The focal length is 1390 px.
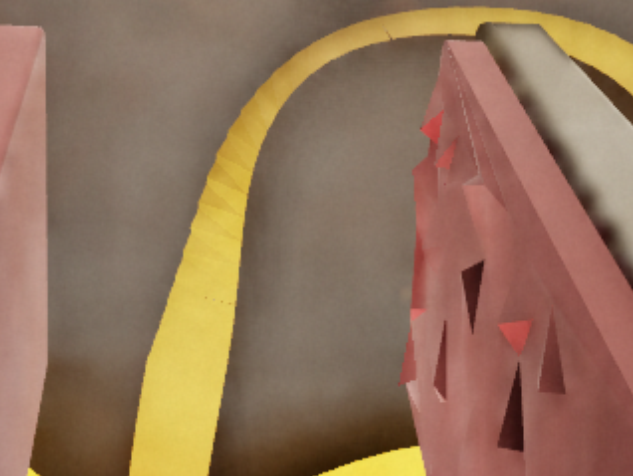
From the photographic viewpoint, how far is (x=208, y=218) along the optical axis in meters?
0.15

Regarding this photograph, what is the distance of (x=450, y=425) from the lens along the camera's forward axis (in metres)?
0.07

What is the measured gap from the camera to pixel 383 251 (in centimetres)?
15.6

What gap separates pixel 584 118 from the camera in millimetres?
63

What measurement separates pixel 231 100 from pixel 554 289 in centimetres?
10.3

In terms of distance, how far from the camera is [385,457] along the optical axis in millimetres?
151

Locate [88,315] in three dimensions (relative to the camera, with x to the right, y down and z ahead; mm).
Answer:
(-25, 9, 154)

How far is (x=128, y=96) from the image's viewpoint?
150 millimetres

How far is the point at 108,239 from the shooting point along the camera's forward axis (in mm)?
153

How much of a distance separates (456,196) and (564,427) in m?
0.02

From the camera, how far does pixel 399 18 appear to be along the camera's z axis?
150mm

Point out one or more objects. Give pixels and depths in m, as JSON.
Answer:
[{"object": "thin yellow ribbon", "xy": [192, 423], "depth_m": 0.153}]

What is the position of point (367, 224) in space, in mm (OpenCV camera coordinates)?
(6, -2, 155)
